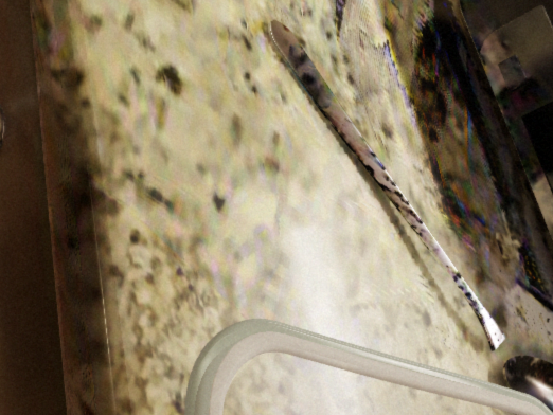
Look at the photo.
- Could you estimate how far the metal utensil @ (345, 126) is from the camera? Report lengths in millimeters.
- 369 millimeters or so.
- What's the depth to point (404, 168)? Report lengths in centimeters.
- Roughly 39.2 centimeters.
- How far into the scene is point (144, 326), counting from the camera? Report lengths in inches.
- Maybe 10.2 inches.
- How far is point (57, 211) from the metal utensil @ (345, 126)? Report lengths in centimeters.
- I'd say 15.1 centimeters.
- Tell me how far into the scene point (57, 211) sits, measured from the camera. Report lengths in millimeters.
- Close to 275 millimeters.
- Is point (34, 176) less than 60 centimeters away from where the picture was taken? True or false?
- True
